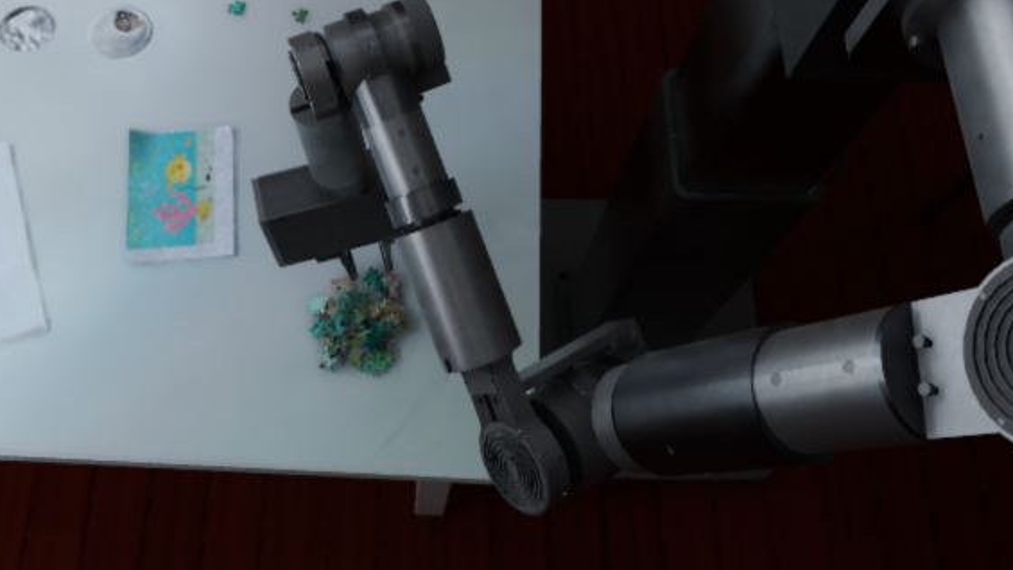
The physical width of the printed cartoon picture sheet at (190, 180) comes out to 4.1 inches.
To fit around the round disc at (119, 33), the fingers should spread 2.7 inches.
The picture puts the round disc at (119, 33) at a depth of 43.3 inches.
